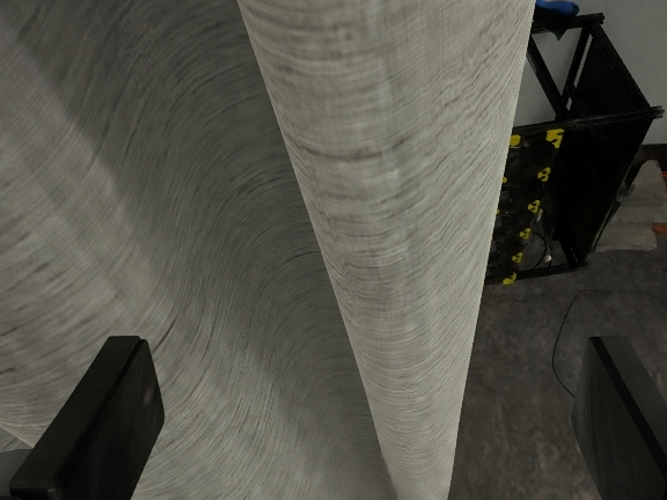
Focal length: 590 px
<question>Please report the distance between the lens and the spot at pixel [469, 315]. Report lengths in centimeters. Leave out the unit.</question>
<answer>24.1</answer>
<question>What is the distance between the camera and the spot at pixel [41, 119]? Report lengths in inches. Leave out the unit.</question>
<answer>6.1</answer>
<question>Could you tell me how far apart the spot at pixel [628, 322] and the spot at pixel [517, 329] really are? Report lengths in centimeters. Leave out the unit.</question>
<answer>32.2</answer>
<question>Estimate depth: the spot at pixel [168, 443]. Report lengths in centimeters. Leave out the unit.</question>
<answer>28.1</answer>
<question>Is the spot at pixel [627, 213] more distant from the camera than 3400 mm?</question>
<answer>no</answer>
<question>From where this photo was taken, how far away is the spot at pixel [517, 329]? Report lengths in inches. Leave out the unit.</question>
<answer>65.5</answer>
